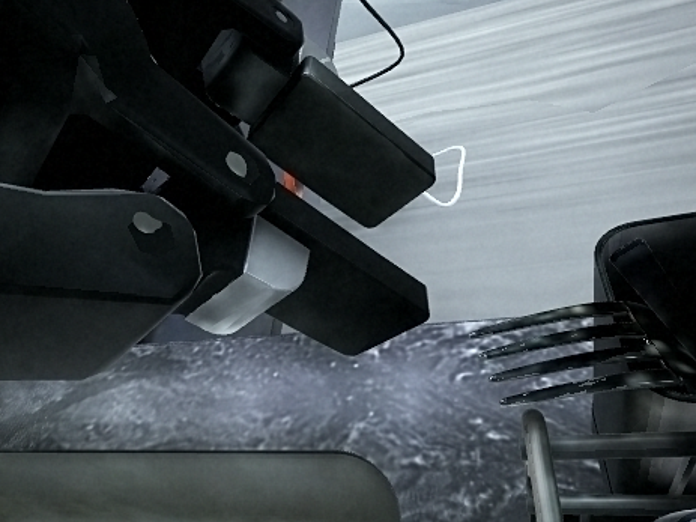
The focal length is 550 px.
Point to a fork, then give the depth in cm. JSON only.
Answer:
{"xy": [665, 354], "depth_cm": 13.6}

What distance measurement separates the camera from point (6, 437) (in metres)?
0.384

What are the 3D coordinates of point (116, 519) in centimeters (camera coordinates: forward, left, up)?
(45.6, 20.5, -22.9)

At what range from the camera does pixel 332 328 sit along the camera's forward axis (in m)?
0.100

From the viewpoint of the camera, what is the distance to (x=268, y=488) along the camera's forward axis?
36.5cm

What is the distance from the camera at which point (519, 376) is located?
12.9cm

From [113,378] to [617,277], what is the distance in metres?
0.349

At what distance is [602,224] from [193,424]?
1368 mm

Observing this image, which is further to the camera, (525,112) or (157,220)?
(525,112)

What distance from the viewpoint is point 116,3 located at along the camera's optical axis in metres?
0.066

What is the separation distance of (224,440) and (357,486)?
90 millimetres

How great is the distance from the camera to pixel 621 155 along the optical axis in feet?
5.311

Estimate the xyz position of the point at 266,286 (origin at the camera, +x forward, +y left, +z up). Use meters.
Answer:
(0.075, 0.011, -0.004)

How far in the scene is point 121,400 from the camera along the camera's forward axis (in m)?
0.378

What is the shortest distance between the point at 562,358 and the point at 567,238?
56.64 inches

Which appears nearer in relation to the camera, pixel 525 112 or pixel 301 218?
pixel 301 218

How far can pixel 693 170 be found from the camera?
4.957 feet

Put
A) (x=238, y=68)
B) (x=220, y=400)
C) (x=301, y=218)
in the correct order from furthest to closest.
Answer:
(x=220, y=400)
(x=238, y=68)
(x=301, y=218)
